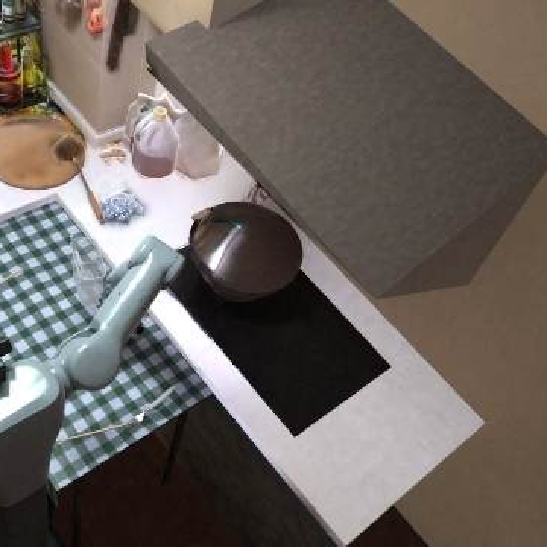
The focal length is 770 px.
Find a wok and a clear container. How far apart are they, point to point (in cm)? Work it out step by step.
Wok: pixel (269, 249), depth ≈ 235.2 cm
Clear container: pixel (82, 280), depth ≈ 226.0 cm
Gap in the image plane ≈ 55.1 cm
Depth gap = 235.2 − 226.0 = 9.2 cm
Straight-line distance = √(gap in the image plane² + depth gap²) = √(55.1² + 9.2²) = 55.9 cm
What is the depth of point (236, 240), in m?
2.334
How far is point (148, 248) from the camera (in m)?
1.784
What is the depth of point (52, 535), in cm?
250.2
